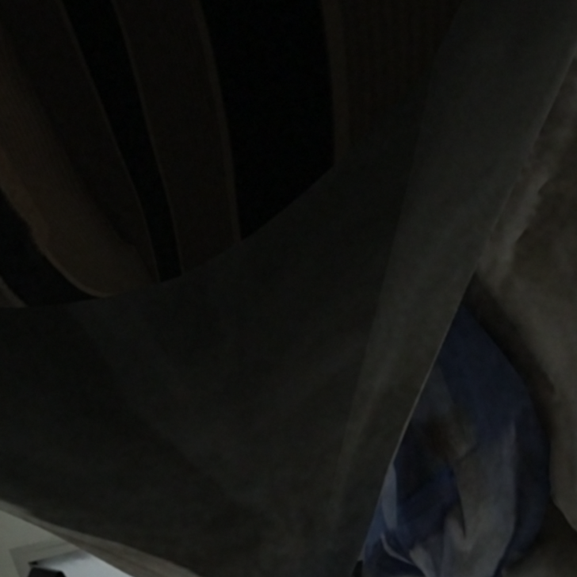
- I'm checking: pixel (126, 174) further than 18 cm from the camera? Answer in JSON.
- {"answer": true}
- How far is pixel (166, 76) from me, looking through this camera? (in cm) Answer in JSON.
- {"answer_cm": 23.1}
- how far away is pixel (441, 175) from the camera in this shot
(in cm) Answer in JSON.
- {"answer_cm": 2.4}
